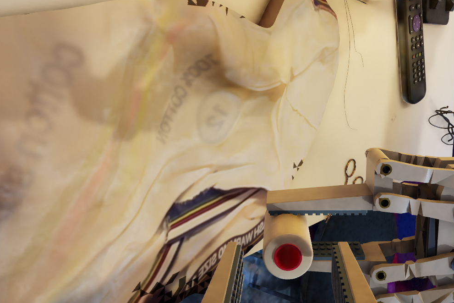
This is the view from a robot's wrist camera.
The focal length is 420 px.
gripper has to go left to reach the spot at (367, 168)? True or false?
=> False.
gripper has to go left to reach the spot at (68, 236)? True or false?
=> True.
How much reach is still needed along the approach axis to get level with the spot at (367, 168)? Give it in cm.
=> 5.1 centimeters.
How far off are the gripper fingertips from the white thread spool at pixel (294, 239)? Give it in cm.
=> About 1.2 centimeters from the white thread spool at pixel (294, 239).
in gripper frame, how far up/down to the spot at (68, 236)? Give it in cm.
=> The gripper's vertical error to the spot at (68, 236), expressed in its own frame, is 2.7 centimeters down.
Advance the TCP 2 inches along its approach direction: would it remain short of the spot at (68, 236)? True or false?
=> True.
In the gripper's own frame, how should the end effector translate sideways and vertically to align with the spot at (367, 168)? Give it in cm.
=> The sideways and vertical offset from the gripper's axis to the spot at (367, 168) is 4.7 centimeters right and 3.0 centimeters up.
